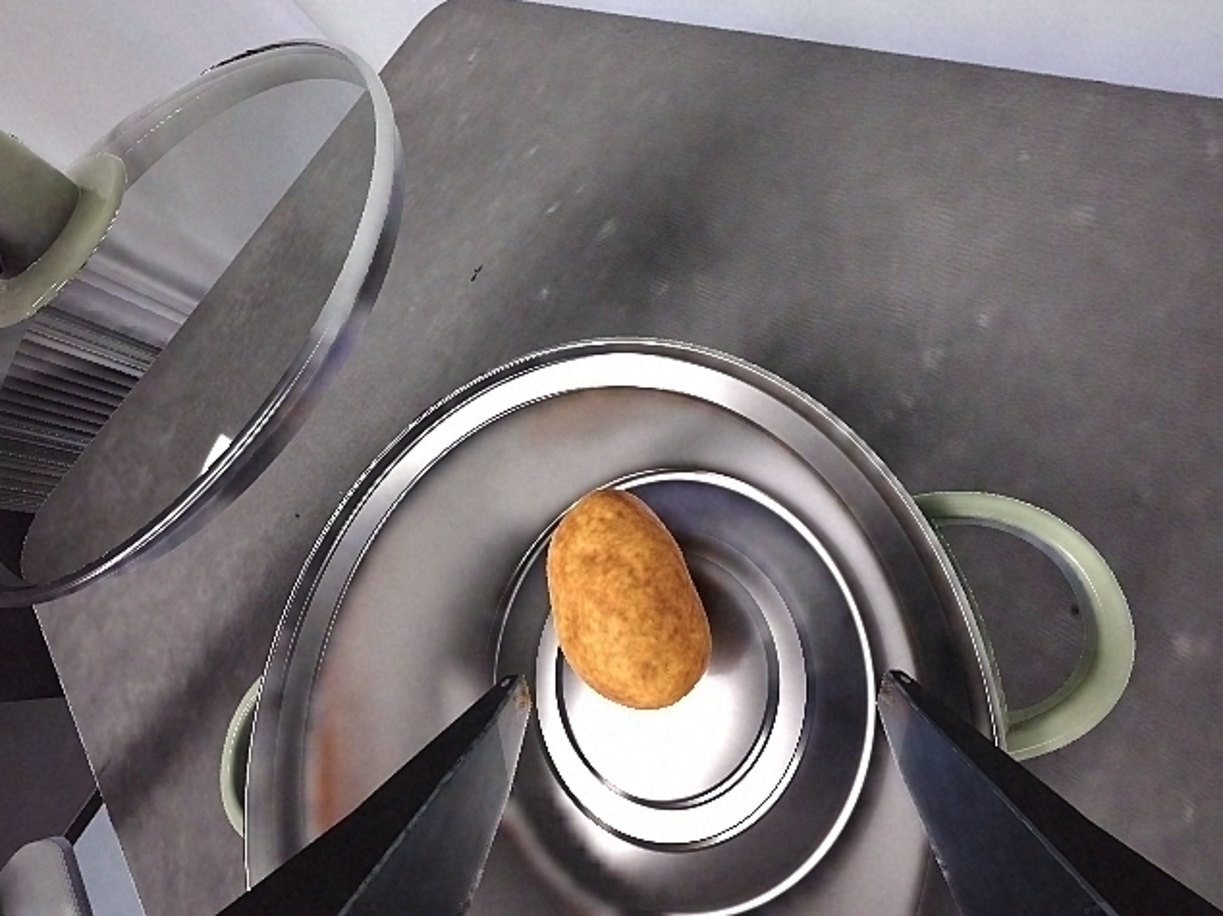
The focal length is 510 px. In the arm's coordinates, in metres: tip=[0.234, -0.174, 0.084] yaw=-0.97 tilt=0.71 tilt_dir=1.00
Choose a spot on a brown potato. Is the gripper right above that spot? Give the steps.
Brown potato: pixel (614, 618)
Spot straight below the gripper: (787, 656)
Error right in the picture ≈ -0.056 m
Error up in the picture ≈ 0.015 m
Picture right, in the arm's axes = (cos(yaw), sin(yaw)) = (cos(-0.97), sin(-0.97)) = (0.565, -0.825)
Picture up, in the arm's axes = (-sin(yaw), cos(yaw)) = (0.825, 0.565)
Move = error right × picture right + error up × picture up = -0.056 × (0.565, -0.825) + 0.015 × (0.825, 0.565) = (-0.019, 0.055) m
Target = tip + move = (0.234, -0.174) + (-0.019, 0.055) = (0.215, -0.119) m
Distance to move = √((-0.019)² + 0.055²) = 0.058 m
Lined up (within 0.02 m)? 0.058 ≥ 0.02, so no
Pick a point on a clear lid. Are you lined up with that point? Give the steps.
Clear lid: pixel (170, 378)
Spot straight below the gripper: (787, 656)
Error right in the picture ≈ -0.146 m
Error up in the picture ≈ 0.079 m
Picture right, in the arm's axes = (cos(yaw), sin(yaw)) = (cos(-0.97), sin(-0.97)) = (0.565, -0.825)
Picture up, in the arm's axes = (-sin(yaw), cos(yaw)) = (0.825, 0.565)
Move = error right × picture right + error up × picture up = -0.146 × (0.565, -0.825) + 0.079 × (0.825, 0.565) = (-0.017, 0.165) m
Target = tip + move = (0.234, -0.174) + (-0.017, 0.165) = (0.217, -0.009) m
Distance to move = √((-0.017)² + 0.165²) = 0.166 m
Lined up (within 0.02 m)? 0.166 ≥ 0.02, so no
